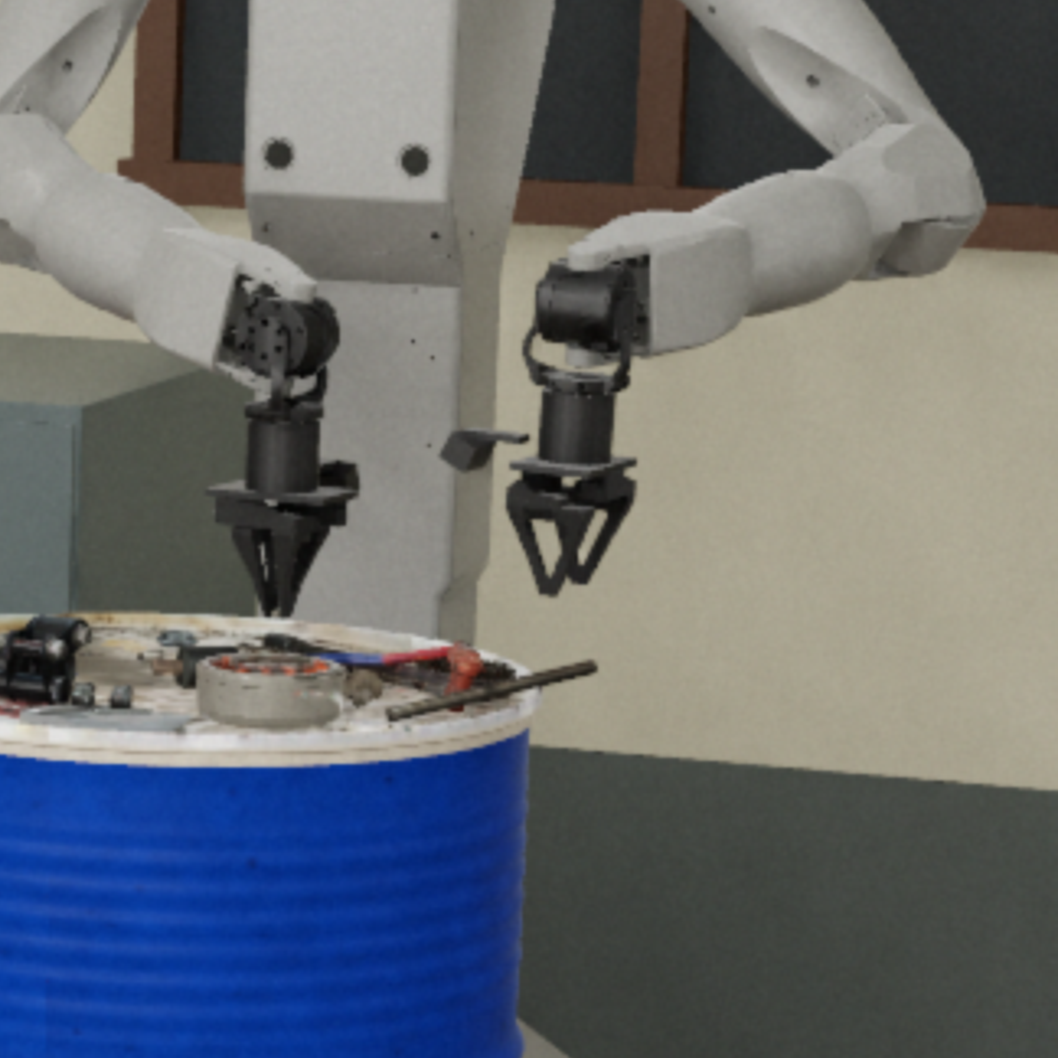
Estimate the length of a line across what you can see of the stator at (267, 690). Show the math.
True size ≈ 11.3 cm
Endpoints: (196, 690), (342, 690)
Apparent size = 342 - 196 = 146 px
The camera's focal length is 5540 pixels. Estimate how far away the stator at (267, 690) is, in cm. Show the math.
Distance = focal length × true size / apparent size = 5540 × 11.3 / 146 = 428.8 cm
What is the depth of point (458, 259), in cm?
476.1
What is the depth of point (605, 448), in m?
4.25
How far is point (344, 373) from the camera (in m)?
4.82
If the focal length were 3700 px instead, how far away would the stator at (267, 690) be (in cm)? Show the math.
Distance = focal length × true size / apparent size = 3700 × 11.3 / 146 = 286.4 cm
